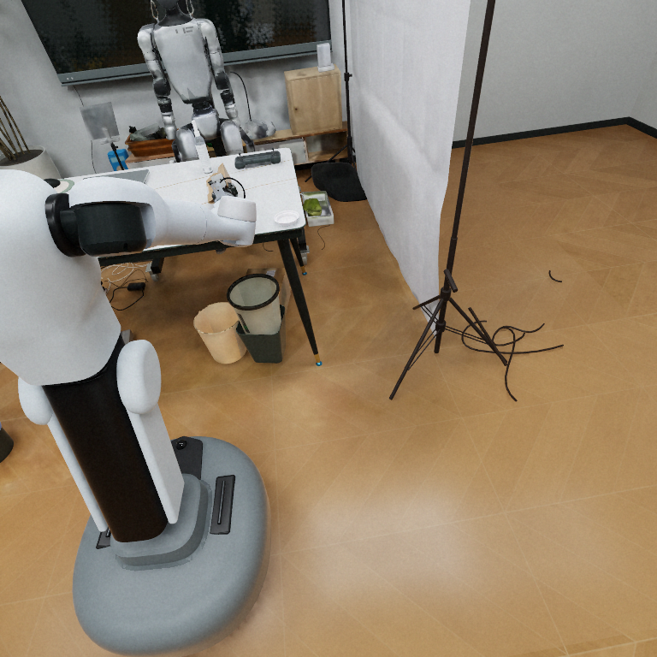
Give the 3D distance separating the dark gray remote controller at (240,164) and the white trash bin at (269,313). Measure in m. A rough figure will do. 0.7 m
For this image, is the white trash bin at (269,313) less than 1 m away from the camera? no
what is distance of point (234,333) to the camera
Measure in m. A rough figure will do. 1.9 m
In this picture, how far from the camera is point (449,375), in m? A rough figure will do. 1.8 m
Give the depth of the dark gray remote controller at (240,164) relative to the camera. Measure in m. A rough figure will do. 1.8 m
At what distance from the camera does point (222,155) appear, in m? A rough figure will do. 2.7 m
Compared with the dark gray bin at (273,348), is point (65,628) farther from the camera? no
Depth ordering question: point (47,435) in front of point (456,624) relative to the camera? no
